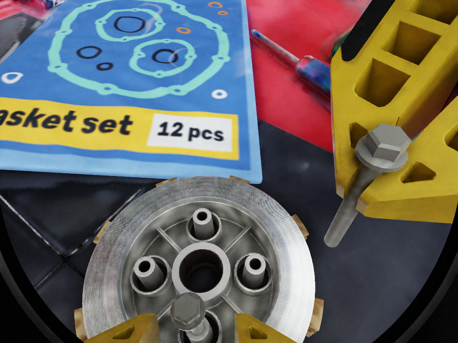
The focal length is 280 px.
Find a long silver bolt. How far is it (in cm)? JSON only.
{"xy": [192, 319], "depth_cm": 8.7}
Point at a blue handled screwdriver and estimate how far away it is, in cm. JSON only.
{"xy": [310, 73], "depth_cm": 26.5}
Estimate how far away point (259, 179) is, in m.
0.199
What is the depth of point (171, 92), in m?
0.257
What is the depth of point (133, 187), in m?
0.201
